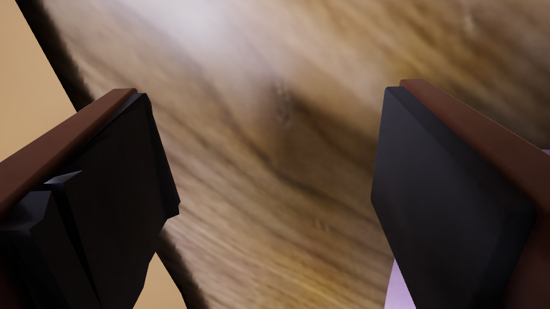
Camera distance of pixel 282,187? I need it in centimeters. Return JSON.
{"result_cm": 11.1}
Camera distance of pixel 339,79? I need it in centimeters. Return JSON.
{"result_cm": 9.6}
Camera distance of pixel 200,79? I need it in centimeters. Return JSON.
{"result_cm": 10.0}
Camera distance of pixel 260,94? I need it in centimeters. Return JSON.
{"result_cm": 10.0}
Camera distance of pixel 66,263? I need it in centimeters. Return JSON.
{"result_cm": 3.5}
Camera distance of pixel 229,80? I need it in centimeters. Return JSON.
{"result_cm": 9.9}
